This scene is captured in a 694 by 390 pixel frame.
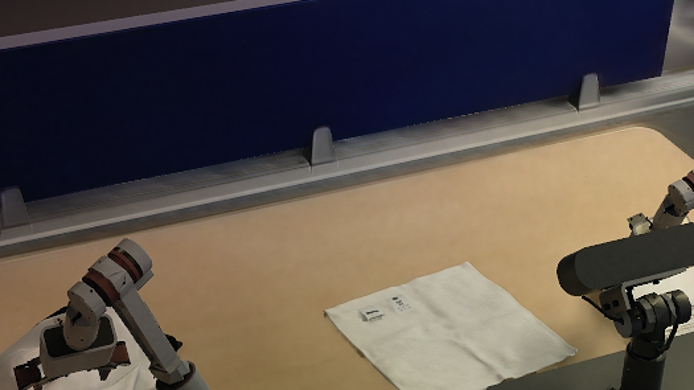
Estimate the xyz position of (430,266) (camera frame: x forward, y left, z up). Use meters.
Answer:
(2.471, -0.147, -0.126)

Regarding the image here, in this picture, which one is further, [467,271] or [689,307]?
[467,271]

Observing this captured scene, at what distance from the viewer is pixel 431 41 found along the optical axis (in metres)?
2.643

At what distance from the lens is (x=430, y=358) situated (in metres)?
2.243

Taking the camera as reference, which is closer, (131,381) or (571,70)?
(131,381)

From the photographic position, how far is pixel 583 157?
9.199 feet

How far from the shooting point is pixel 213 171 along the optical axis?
262.8 centimetres

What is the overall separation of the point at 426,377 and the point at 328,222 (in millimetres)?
480

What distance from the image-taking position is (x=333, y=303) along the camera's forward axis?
2.373 m

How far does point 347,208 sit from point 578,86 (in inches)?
22.45

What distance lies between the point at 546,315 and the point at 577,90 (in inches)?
26.04

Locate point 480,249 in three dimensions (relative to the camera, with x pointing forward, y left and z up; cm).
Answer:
(251.9, -24.0, -9.7)

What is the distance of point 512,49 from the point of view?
2.729 metres

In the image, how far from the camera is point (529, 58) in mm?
2757

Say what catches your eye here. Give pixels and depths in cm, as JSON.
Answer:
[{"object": "white towel", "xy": [424, 337], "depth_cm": 228.6}]

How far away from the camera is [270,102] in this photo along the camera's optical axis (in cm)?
256.9

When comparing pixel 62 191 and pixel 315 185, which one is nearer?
pixel 62 191

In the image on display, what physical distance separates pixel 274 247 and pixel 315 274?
111mm
